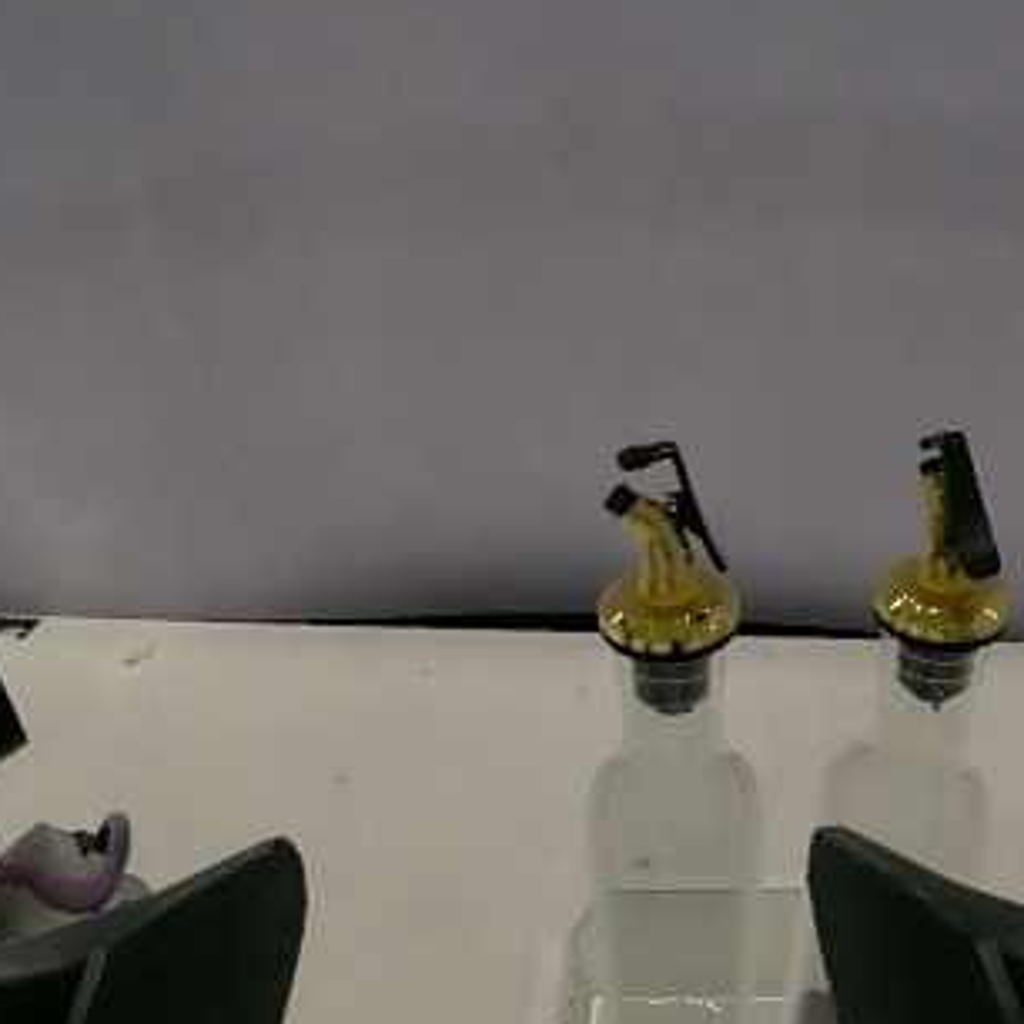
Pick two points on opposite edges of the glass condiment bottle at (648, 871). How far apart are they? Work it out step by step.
Actual span ≈ 5.2 cm
Edges: (586, 871), (762, 871)
Span in pixels = 762 - 586 = 176 px
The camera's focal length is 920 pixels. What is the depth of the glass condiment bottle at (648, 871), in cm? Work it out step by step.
Distance from the camera = focal length · actual span / span in pixels = 920 · 5.2 / 176 = 27.2 cm
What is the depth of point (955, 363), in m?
0.55
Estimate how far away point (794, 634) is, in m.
0.76
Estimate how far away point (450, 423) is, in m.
0.65
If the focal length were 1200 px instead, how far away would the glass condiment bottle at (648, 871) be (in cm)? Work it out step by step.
Distance from the camera = focal length · actual span / span in pixels = 1200 · 5.2 / 176 = 35.5 cm
